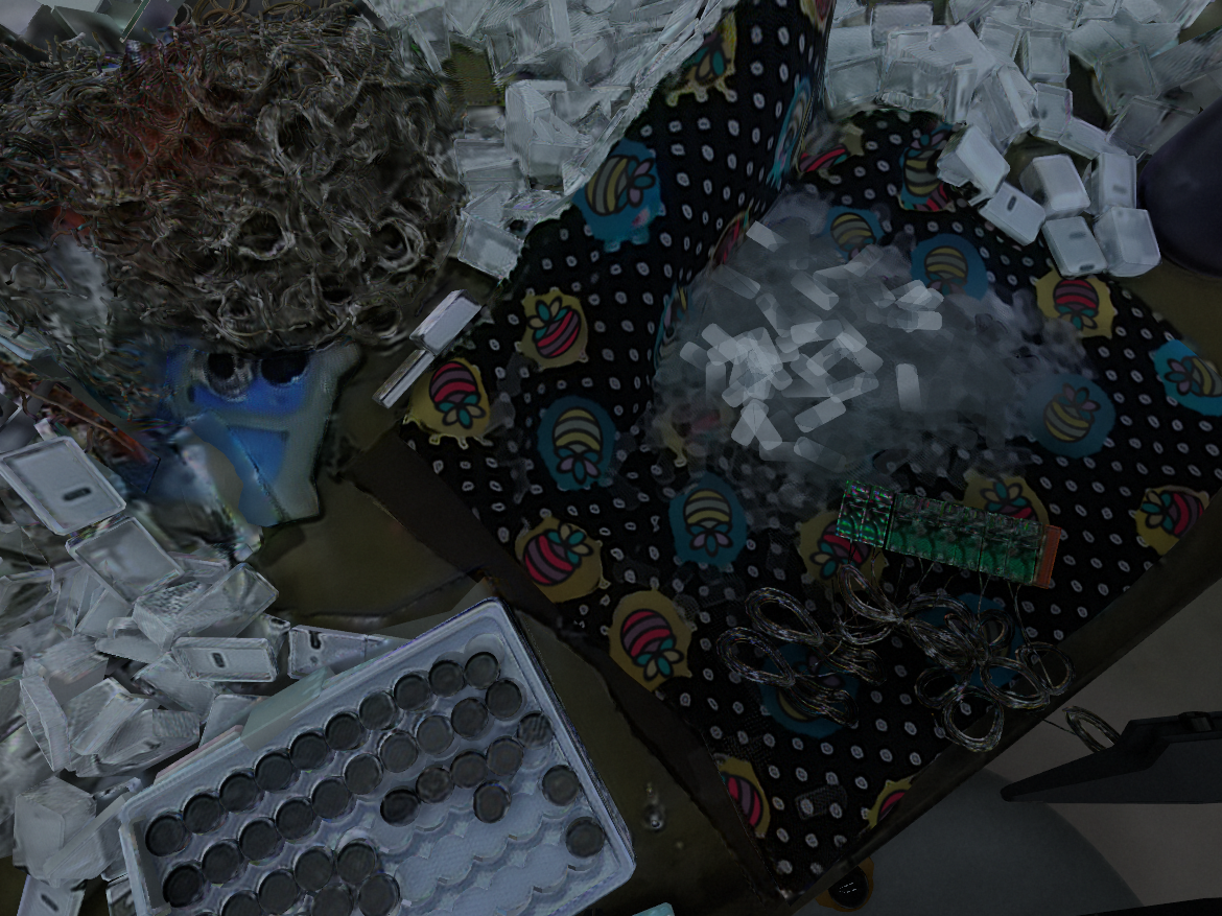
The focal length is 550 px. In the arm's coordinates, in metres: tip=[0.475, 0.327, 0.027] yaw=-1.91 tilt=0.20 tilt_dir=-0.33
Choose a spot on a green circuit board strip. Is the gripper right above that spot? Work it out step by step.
Green circuit board strip: pixel (944, 539)
Spot straight below the gripper: (595, 890)
Error right in the image ≈ 0.126 m
Error up in the image ≈ 0.106 m
Image right, in the arm's axes = (cos(yaw), sin(yaw)) = (cos(-1.91), sin(-1.91)) = (-0.333, -0.943)
Image up, in the arm's axes = (-sin(yaw), cos(yaw)) = (0.943, -0.333)
Move = error right * image right + error up * image up = 0.126 * (-0.333, -0.943) + 0.106 * (0.943, -0.333) = (0.058, -0.154) m
New position = tip + move = (0.475, 0.327) + (0.058, -0.154) = (0.533, 0.173) m
Length of the move = sqrt(0.058^2 + (-0.154)^2) = 0.165 m
Lined up (within 0.02 m)? 0.165 >= 0.02, so no
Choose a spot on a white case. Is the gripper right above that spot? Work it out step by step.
White case: pixel (1060, 232)
Spot straight below the gripper: (595, 890)
Error right in the image ≈ 0.196 m
Error up in the image ≈ 0.239 m
Image right, in the arm's axes = (cos(yaw), sin(yaw)) = (cos(-1.91), sin(-1.91)) = (-0.333, -0.943)
Image up, in the arm's axes = (-sin(yaw), cos(yaw)) = (0.943, -0.333)
Move = error right * image right + error up * image up = 0.196 * (-0.333, -0.943) + 0.239 * (0.943, -0.333) = (0.160, -0.264) m
New position = tip + move = (0.475, 0.327) + (0.160, -0.264) = (0.635, 0.063) m
Length of the move = sqrt(0.160^2 + (-0.264)^2) = 0.309 m
Lined up (within 0.02 m)? 0.309 >= 0.02, so no
